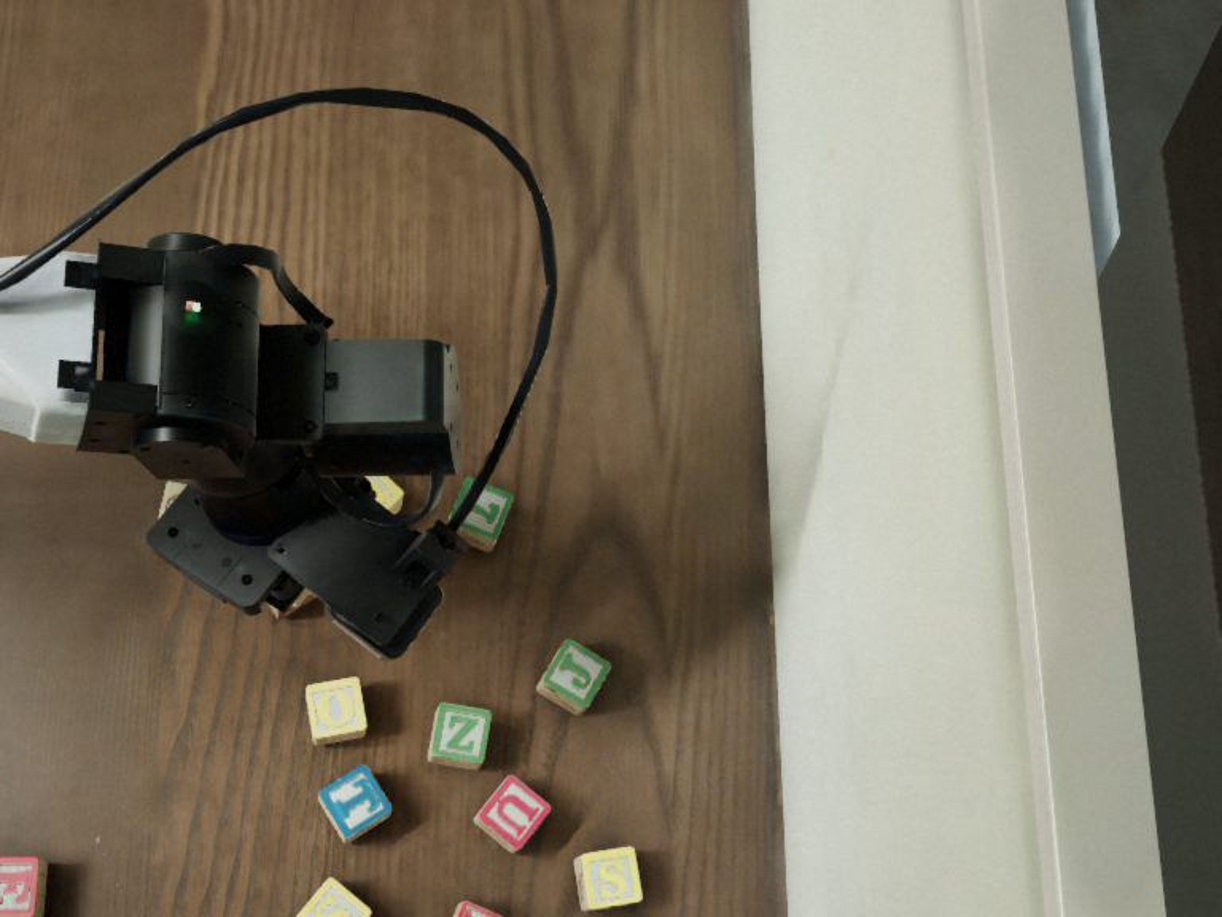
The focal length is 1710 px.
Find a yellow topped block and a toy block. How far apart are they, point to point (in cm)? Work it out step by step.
Yellow topped block: at (605, 879), depth ≈ 93.1 cm
Toy block: at (576, 666), depth ≈ 96.3 cm
Difference across the image ≈ 11.3 cm
Depth difference = 96.3 - 93.1 = 3.2 cm
Total distance = √(difference across the image² + depth difference²) = √(11.3² + 3.2²) = 11.7 cm
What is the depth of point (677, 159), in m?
1.101
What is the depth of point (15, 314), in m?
0.616
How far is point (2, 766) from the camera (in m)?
0.927
